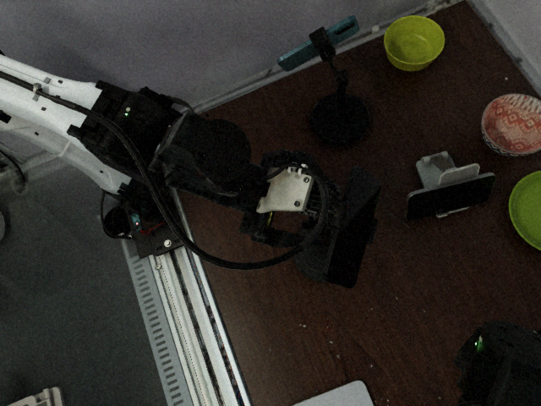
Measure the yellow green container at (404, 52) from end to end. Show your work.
Physical span ~ 11.2 cm
Edges: (391, 63), (433, 21)
Span in the image = sqrt((433 - 391)**2 + (63 - 21)**2) = 59 px
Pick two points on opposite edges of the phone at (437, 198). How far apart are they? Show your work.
Physical span ~ 15.0 cm
Edges: (405, 207), (493, 185)
Span in the image = sqrt((493 - 405)**2 + (207 - 185)**2) = 91 px
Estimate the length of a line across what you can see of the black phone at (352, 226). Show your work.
Physical span ~ 14.8 cm
Edges: (336, 284), (368, 171)
Span in the image = sqrt((368 - 336)**2 + (284 - 171)**2) = 117 px
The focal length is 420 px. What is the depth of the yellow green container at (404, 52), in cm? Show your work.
Distance from the camera = focal length * physical span / span in the image = 420 * 11.2 / 59 = 79.7 cm
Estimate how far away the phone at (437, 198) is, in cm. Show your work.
Distance from the camera = focal length * physical span / span in the image = 420 * 15.0 / 91 = 69.2 cm
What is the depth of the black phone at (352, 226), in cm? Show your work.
Distance from the camera = focal length * physical span / span in the image = 420 * 14.8 / 117 = 53.1 cm
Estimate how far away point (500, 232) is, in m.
0.726
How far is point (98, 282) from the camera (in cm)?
78.5
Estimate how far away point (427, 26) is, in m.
0.832
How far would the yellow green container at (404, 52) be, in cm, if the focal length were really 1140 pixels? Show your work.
Distance from the camera = focal length * physical span / span in the image = 1140 * 11.2 / 59 = 216.4 cm
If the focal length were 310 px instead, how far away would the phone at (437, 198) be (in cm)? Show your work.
Distance from the camera = focal length * physical span / span in the image = 310 * 15.0 / 91 = 51.1 cm
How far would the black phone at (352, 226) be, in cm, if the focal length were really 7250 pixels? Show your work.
Distance from the camera = focal length * physical span / span in the image = 7250 * 14.8 / 117 = 917.1 cm
